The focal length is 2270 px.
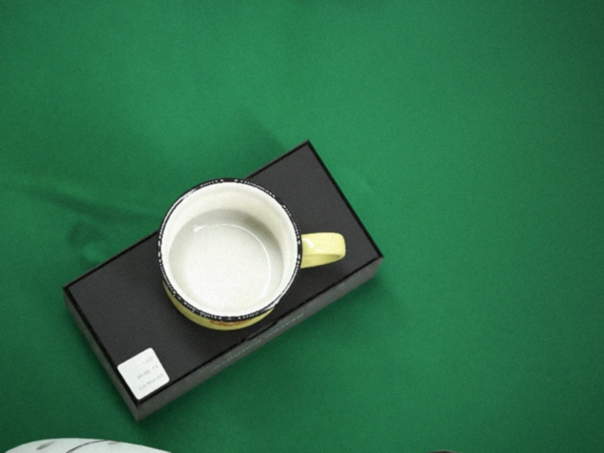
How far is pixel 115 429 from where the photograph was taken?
1614 millimetres

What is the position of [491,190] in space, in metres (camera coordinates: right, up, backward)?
(0.139, 0.026, -1.669)

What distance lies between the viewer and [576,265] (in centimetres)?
166.1

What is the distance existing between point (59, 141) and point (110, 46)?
8.0cm

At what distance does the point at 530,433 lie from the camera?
163.3cm

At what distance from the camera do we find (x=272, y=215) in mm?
1511

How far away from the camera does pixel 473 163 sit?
167.2 cm

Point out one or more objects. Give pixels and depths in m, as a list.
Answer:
- yellow mug (227, 233): 1.564 m

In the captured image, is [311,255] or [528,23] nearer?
[311,255]

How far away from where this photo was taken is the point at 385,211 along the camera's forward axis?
1660 mm

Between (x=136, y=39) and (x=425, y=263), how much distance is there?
0.883ft

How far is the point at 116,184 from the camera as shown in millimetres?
1651

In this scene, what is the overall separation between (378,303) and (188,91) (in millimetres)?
209

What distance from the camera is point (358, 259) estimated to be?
157.4cm

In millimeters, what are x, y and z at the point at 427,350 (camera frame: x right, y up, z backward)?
(90, -89, -1641)

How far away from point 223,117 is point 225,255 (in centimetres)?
14.6

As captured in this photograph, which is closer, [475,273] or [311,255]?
[311,255]
